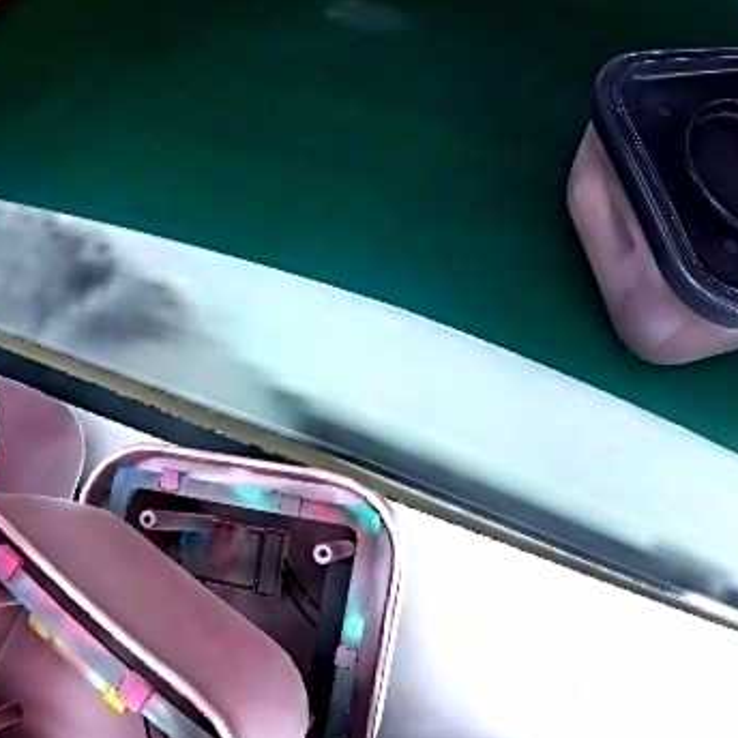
[request] Quick one: depth of the spot at pixel column 288, row 185? Answer in inches. No need to be exact.
[reply] 9 inches.
[request] For this image, determine the depth of the spot at pixel column 554, row 219. Answer in inches. No need to be exact.
[reply] 9 inches.
[request] Give me the range from the camera to the spot at pixel column 417, row 320. Answer in inches. No need to be exact.
[reply] 8 inches.
[request] What's the depth of the spot at pixel column 275, row 228 in this frame? Answer in inches. No need to be exact.
[reply] 9 inches.
[request] How far does the camera sit from the spot at pixel column 249, row 329? Answer in inches. No need to be exact.
[reply] 8 inches.
[request] Tell me which of the spot at pixel column 262, row 249 and the spot at pixel column 262, row 709 sits nearer to the lens.
[reply] The spot at pixel column 262, row 709.
[request] Taking depth into account, what's the distance between the spot at pixel column 417, row 320 and the spot at pixel column 262, row 709? Answer in inches. No need to be exact.
[reply] 6 inches.
[request] If you measured straight from the spot at pixel column 288, row 185 to the spot at pixel column 554, row 219 with a ruler, what would you get? Answer in inches. No need to be exact.
[reply] 4 inches.
